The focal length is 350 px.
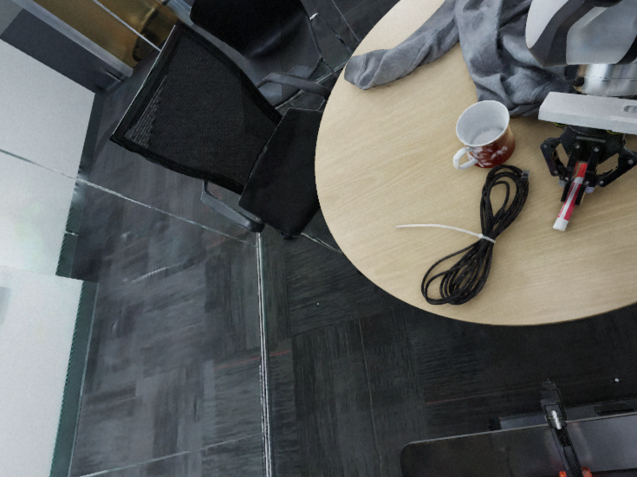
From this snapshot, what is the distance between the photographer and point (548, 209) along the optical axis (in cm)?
57.8

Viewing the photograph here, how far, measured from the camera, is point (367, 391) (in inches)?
57.13

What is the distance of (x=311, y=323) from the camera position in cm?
171.6

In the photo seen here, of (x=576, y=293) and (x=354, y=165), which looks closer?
(x=576, y=293)

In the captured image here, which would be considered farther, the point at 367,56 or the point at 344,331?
the point at 344,331

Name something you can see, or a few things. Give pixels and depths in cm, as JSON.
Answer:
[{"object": "chair", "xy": [210, 130], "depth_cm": 138.3}, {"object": "red mug", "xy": [479, 128], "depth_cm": 67.4}, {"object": "black coiled cable", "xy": [486, 235], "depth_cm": 58.9}]

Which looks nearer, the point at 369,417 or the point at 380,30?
the point at 380,30

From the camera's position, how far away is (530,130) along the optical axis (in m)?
0.634

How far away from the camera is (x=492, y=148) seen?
60.4cm

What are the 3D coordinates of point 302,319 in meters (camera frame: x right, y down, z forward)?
(-0.066, 0.399, 1.754)

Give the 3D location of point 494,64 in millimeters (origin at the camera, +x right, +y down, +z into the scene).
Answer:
(360, -354, 673)

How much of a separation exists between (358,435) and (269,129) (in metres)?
1.340

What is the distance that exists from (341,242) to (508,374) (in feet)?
2.760

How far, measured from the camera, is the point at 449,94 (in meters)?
0.764

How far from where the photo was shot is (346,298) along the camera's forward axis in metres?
1.643

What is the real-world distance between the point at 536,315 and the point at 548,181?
24.3cm

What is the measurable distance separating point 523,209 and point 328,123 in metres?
0.569

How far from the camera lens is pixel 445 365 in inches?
50.96
